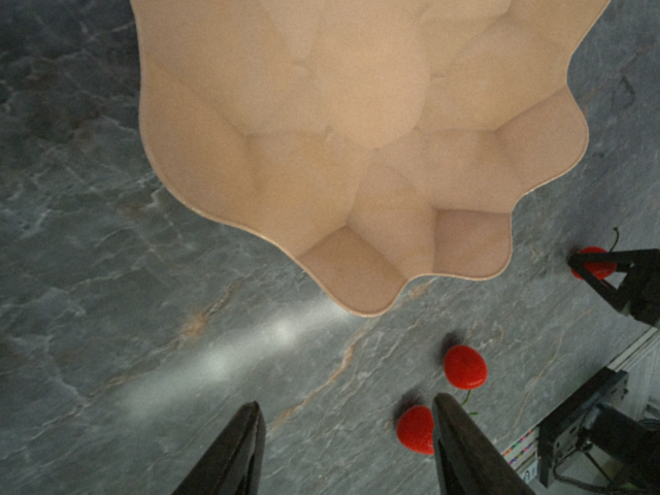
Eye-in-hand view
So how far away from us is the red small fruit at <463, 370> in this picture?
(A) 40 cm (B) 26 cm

(B)

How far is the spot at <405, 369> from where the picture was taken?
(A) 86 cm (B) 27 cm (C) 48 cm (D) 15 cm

(B)

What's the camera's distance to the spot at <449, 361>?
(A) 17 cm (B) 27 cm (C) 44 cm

(B)

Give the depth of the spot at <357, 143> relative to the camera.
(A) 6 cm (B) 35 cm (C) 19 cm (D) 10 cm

(C)

